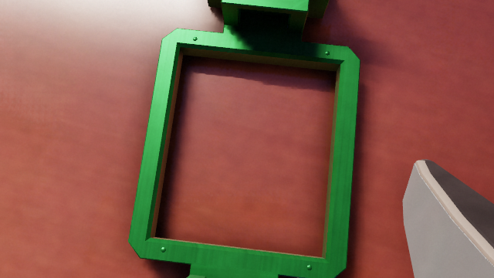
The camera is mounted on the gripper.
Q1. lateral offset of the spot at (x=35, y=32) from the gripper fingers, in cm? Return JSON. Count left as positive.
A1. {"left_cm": 5.6}

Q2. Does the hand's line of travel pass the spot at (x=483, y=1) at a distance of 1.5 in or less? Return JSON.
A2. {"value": false}

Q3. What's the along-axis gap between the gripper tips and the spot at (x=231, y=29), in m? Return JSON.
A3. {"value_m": 0.060}

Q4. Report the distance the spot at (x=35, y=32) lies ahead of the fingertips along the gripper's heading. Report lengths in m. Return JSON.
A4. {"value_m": 0.069}

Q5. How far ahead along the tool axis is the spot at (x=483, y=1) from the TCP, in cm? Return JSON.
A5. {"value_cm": 7.6}

